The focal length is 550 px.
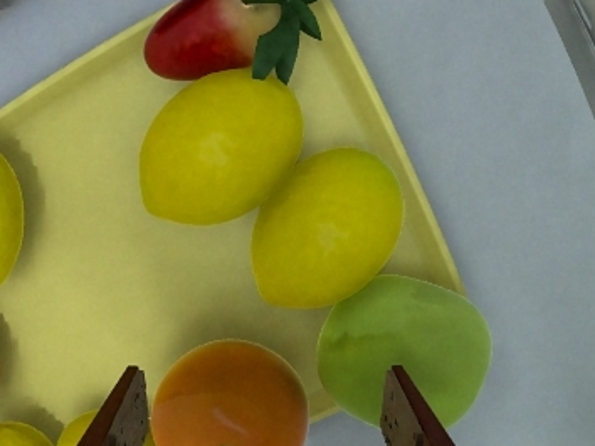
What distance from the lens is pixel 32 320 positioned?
273 mm

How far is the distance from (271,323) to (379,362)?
0.083 metres

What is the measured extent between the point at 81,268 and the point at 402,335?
0.540ft

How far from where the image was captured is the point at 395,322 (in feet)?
0.700

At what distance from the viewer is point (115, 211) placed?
0.262 m

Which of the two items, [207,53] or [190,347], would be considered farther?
[190,347]

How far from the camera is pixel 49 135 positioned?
25.2 centimetres

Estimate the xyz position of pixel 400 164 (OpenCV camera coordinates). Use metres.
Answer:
(0.049, -0.027, 0.253)

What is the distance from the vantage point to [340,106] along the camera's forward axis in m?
0.257

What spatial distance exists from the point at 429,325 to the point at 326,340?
0.045 meters

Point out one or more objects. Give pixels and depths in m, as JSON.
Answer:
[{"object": "red strawberry", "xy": [182, 51], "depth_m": 0.214}, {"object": "yellow lemon", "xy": [355, 189], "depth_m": 0.213}, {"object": "orange", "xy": [251, 433], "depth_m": 0.222}]

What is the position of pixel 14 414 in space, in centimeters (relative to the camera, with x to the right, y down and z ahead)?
(-16.9, 11.7, 28.6)

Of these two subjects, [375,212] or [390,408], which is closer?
[390,408]

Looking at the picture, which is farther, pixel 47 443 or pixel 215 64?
pixel 47 443

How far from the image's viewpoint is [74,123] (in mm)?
252

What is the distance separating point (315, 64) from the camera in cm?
25.2

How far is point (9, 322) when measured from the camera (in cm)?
27.3

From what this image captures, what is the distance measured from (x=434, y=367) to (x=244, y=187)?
0.102 meters
